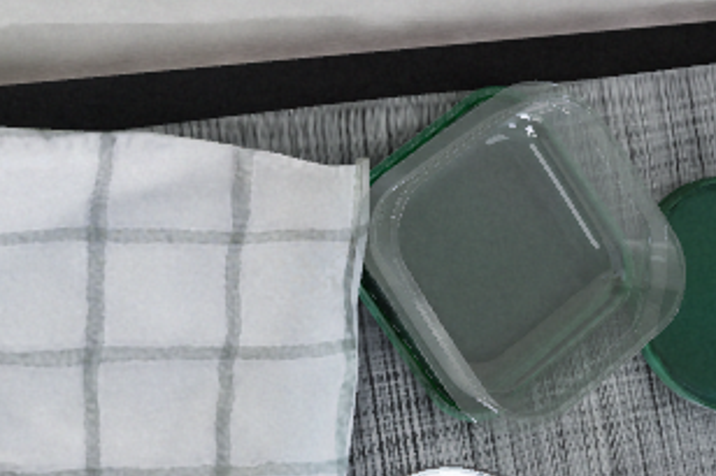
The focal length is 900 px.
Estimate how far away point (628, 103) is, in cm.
32.8
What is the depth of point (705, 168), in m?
0.333
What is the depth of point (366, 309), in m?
0.297
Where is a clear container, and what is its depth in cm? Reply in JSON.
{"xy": [556, 231], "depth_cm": 30.7}
